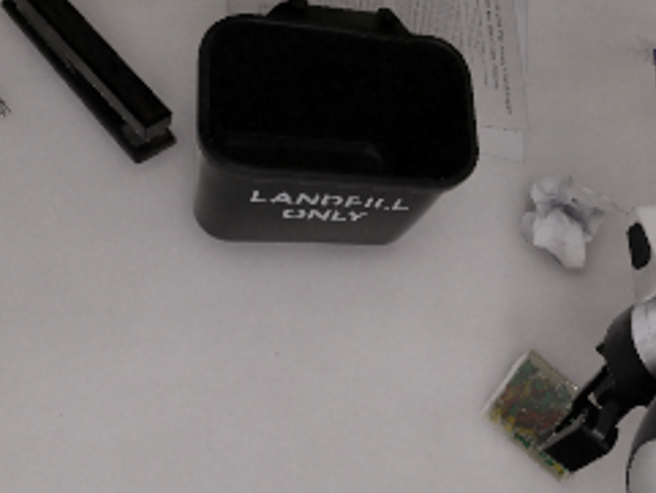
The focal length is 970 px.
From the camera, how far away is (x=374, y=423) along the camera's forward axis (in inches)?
30.99

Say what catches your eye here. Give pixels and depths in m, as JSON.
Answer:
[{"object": "black landfill bin", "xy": [279, 115], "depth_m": 0.826}, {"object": "black stapler", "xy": [151, 126], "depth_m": 0.779}]

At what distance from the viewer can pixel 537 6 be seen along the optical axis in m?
0.980

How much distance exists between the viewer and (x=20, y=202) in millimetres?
798

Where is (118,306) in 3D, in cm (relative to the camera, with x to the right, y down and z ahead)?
(-14.5, 4.3, 78.3)

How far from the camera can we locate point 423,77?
0.768m

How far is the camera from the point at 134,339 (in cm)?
77.7

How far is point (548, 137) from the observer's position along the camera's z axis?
36.34 inches

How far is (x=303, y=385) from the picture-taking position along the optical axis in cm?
78.8

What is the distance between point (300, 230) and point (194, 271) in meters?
0.089

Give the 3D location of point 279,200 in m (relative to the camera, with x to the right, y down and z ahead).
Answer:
(-0.029, -0.033, 0.715)

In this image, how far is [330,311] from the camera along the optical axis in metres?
0.814

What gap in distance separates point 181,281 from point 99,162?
0.375 ft
